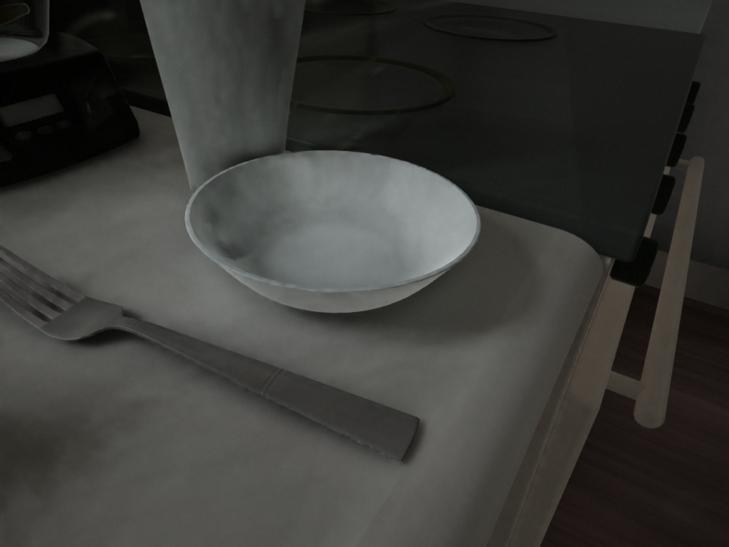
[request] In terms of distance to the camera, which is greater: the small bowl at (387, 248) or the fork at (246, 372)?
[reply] The small bowl
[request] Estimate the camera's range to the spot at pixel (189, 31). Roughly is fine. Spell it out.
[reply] Twenty-five centimetres
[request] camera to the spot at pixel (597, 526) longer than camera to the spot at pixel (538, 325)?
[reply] Yes
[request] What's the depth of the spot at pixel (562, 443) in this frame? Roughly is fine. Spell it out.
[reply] Forty-one centimetres
